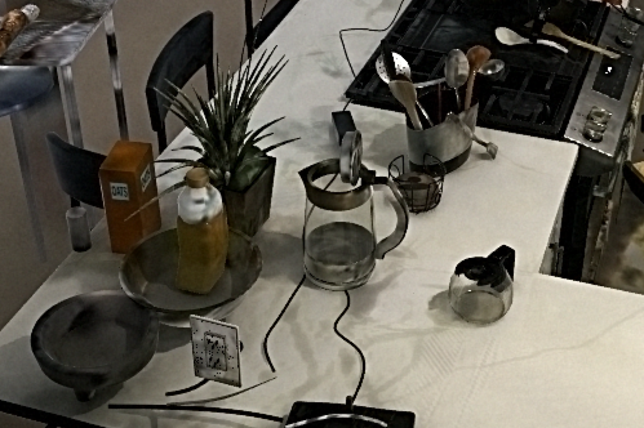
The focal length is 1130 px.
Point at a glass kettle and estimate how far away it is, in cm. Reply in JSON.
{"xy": [334, 253], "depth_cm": 220.5}
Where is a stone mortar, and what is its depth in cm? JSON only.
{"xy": [101, 333], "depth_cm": 205.1}
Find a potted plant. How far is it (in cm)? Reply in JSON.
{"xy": [234, 170], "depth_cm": 227.4}
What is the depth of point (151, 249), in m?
2.211
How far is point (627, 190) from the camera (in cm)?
416.2
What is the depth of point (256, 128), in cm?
274.0
